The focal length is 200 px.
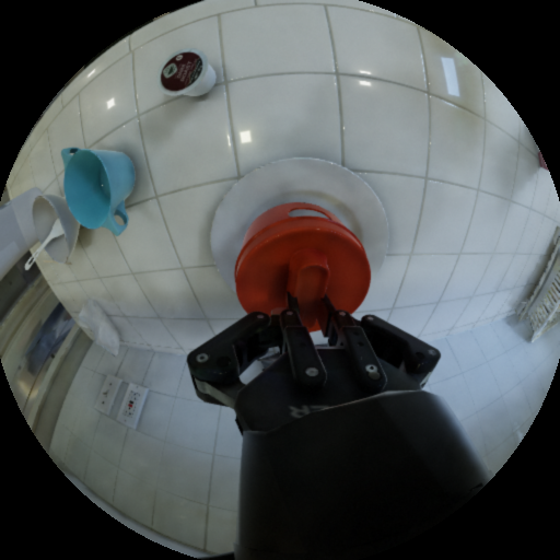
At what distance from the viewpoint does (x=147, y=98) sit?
12.3 centimetres

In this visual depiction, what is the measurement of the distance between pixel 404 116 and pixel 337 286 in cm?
20.4

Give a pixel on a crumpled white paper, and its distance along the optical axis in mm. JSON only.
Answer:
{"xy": [100, 329], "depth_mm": 337}

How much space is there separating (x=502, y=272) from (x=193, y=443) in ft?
2.473

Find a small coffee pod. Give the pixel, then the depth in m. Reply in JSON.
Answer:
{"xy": [179, 77], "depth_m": 0.089}

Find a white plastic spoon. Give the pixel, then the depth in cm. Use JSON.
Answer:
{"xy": [58, 232], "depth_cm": 18.9}

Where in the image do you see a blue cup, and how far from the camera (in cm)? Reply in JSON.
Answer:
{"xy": [100, 183], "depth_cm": 17.3}

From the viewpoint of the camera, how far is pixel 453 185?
174 millimetres

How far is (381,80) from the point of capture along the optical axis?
0.371 feet

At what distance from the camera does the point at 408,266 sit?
25.8cm

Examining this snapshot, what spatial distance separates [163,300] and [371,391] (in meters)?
0.353

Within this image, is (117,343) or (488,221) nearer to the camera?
(488,221)

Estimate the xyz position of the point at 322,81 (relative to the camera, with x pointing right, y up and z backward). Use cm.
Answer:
(4.1, 19.5, -12.4)

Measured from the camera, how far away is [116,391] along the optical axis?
338 mm

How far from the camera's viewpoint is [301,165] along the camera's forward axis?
16.6 centimetres

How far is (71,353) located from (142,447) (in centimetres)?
54.0

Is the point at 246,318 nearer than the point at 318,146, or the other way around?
the point at 246,318

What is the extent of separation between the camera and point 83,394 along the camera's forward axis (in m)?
0.310

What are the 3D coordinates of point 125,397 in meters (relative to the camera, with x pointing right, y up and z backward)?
(-0.381, -0.289, -0.327)

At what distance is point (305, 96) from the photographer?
137 millimetres

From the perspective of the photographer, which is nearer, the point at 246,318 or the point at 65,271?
the point at 246,318
